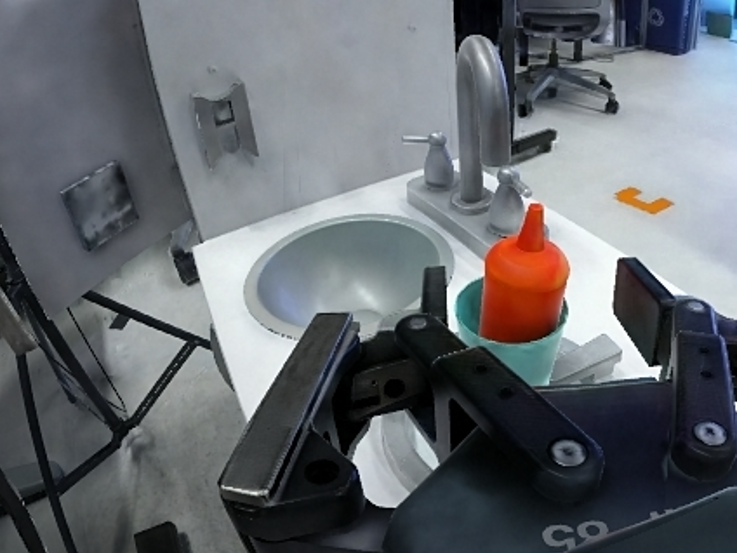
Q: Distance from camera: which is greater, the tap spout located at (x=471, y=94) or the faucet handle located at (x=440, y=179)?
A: the faucet handle
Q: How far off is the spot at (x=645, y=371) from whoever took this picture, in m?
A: around 0.257 m
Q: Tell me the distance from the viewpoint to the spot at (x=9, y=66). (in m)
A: around 0.413 m
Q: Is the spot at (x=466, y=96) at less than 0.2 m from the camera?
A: nope
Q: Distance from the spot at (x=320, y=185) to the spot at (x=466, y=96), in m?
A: around 0.185 m
